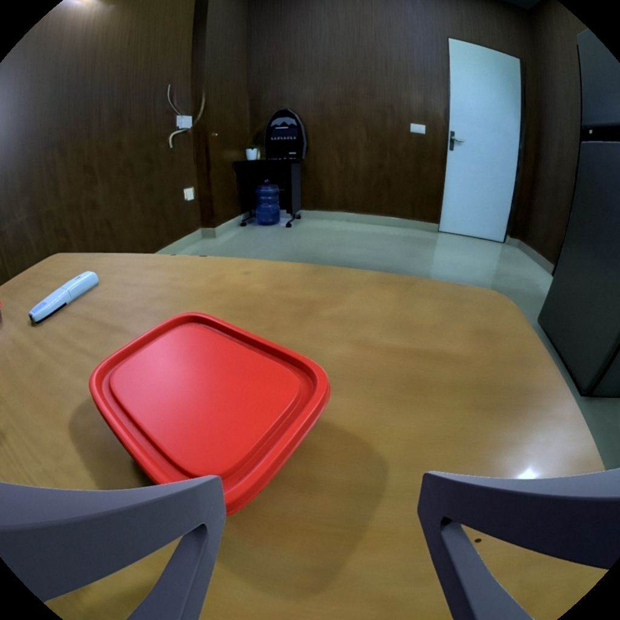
Counting only the direction the gripper points, the surface at [364, 450] is ahead of the jaw tips by 0.110 m.
With respect to the gripper tips, the lateral displacement of the red lid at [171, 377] is 0.093 m left.
Measured against the claw, the surface at [364, 450] lies right.
Only counting the approach direction, the red lid is forward of the fingertip plane by 0.096 m.
